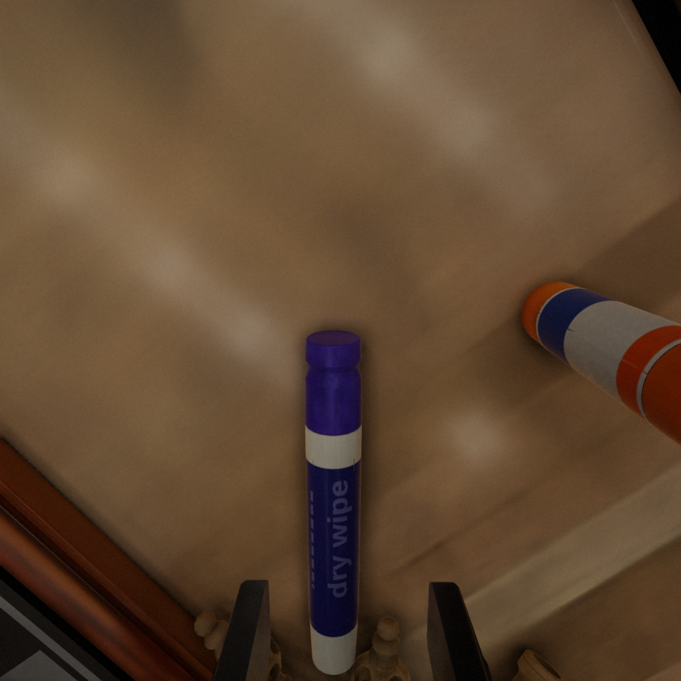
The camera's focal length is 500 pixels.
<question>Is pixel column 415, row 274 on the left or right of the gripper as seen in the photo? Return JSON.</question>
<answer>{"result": "right"}</answer>
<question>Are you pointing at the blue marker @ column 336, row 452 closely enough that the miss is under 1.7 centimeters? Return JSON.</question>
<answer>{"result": false}</answer>
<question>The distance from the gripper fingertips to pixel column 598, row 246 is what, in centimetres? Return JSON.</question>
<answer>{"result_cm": 12.2}</answer>
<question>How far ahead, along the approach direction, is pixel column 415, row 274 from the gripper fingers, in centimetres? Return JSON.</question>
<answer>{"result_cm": 4.6}</answer>
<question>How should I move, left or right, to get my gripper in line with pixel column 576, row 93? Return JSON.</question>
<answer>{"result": "right"}</answer>
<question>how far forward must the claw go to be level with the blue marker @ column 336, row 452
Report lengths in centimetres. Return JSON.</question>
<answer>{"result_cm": 2.9}</answer>
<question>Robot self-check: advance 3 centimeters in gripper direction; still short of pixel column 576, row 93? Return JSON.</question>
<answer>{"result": true}</answer>
